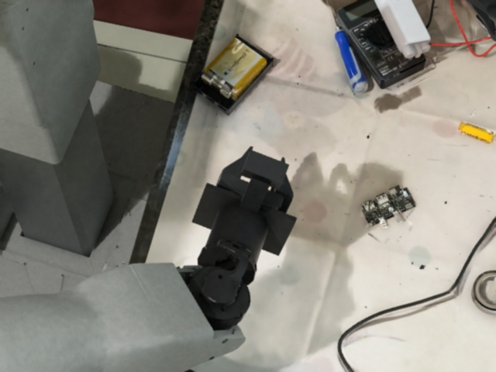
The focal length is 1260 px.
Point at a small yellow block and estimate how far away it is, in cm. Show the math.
Location: (484, 137)
Edges: (458, 127), (492, 138)
Size in the image = √((492 - 458)² + (138 - 127)²) = 36 px
True size ≈ 4.3 cm
Depth = focal length × true size / size in the image = 1260 × 4.3 / 36 = 150.5 cm
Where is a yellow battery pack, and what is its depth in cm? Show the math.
Location: (243, 59)
Edges: (217, 88), (251, 49)
Size in the image = √((251 - 217)² + (88 - 49)²) = 52 px
True size ≈ 6.7 cm
Depth = focal length × true size / size in the image = 1260 × 6.7 / 52 = 162.3 cm
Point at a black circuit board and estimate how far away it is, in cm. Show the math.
Location: (404, 201)
Edges: (367, 220), (412, 196)
Size in the image = √((412 - 367)² + (220 - 196)²) = 51 px
True size ≈ 6.5 cm
Depth = focal length × true size / size in the image = 1260 × 6.5 / 51 = 160.6 cm
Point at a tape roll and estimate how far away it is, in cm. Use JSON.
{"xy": [476, 294], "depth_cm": 146.1}
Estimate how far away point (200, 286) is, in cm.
124.0
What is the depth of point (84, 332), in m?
1.11
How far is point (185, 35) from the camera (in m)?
2.48
